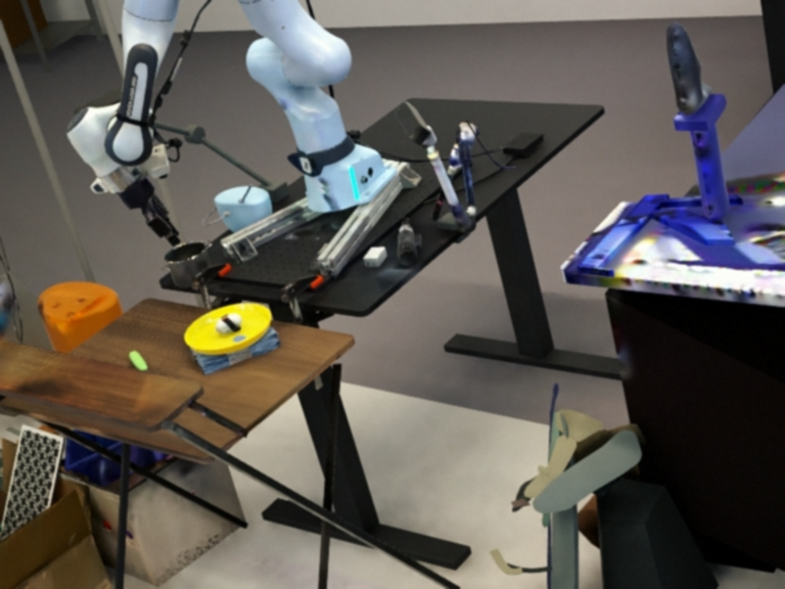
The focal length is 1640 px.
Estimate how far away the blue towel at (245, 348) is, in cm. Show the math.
Physical size ≈ 17.9 cm
Edge pixels: (194, 360), (279, 341)
Size in the image = sqrt((279 - 194)^2 + (360 - 341)^2) = 87 px
Distance = focal length * physical size / size in the image = 1640 * 17.9 / 87 = 337.4 cm
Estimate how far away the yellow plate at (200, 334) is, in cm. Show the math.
Physical size ≈ 18.1 cm
Edge pixels: (187, 343), (270, 315)
Size in the image = sqrt((270 - 187)^2 + (343 - 315)^2) = 88 px
Distance = focal length * physical size / size in the image = 1640 * 18.1 / 88 = 337.3 cm
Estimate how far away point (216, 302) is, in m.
3.596
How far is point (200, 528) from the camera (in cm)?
396.1
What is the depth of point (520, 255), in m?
4.212
